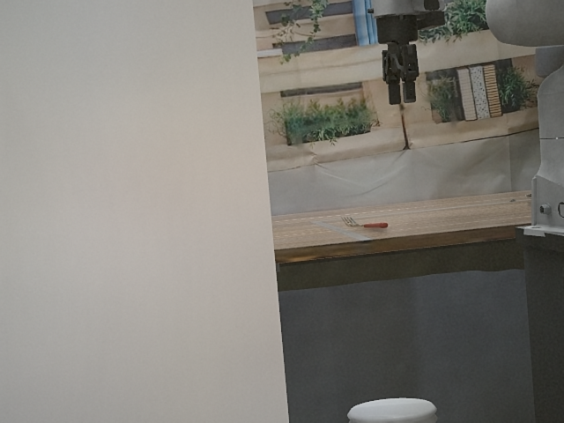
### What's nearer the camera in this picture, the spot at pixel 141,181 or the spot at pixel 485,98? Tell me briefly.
Should be the spot at pixel 141,181.

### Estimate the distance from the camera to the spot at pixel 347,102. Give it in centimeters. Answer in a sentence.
That's 280 cm.

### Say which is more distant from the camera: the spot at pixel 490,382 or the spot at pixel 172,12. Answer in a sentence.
It's the spot at pixel 490,382.

